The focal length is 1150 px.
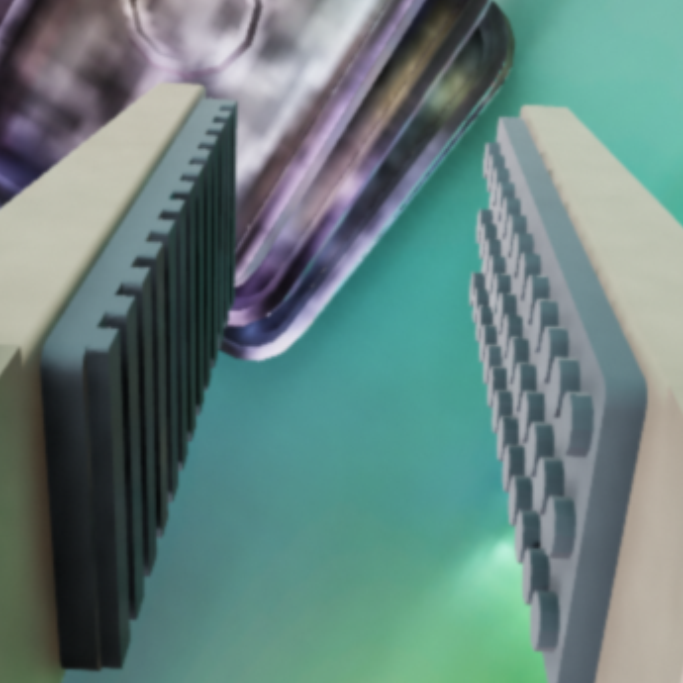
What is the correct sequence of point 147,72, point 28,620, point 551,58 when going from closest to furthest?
point 28,620
point 147,72
point 551,58

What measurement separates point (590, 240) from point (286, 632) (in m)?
0.127

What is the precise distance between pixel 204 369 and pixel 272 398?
3.41 inches

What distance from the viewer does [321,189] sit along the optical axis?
0.461 ft

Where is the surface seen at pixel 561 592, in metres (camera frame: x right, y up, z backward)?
(0.012, -0.013, -0.060)

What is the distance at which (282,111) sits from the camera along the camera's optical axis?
12.8cm

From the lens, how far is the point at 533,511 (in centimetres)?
6.9

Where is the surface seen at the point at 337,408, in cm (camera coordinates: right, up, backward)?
(-0.1, -1.0, -17.6)

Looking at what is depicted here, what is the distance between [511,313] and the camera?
0.083m

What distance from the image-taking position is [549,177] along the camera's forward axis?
84mm

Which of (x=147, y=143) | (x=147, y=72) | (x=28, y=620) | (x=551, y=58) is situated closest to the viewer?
(x=28, y=620)

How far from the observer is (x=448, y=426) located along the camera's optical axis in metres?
0.175

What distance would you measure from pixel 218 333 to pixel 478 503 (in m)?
0.087

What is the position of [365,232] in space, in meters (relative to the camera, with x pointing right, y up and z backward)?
(0.003, 0.014, -0.148)

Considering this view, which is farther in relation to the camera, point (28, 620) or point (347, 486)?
point (347, 486)

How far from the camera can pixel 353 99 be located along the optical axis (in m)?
0.123

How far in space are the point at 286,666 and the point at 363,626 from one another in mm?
14

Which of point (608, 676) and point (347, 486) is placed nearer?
point (608, 676)

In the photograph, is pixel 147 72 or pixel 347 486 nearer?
pixel 147 72

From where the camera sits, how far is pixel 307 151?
12.2 centimetres

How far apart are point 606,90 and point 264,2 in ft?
0.201

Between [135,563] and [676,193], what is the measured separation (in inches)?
4.88

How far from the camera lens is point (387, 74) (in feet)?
0.453
